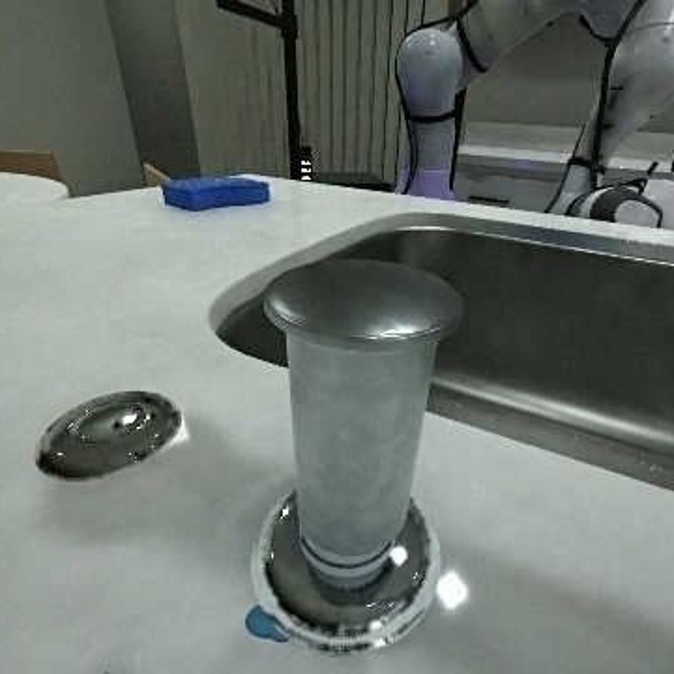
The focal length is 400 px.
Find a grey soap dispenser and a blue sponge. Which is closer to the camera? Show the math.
Grey soap dispenser: at (339, 362), depth ≈ 6.7 cm
Blue sponge: at (212, 191), depth ≈ 47.3 cm
Compare the depths: 6.7 < 47.3
Closer to the camera: grey soap dispenser
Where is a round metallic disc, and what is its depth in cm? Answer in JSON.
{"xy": [100, 425], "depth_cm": 14.4}
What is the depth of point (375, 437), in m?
0.08
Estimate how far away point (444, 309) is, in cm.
7.0
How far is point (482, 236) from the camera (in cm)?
52.7
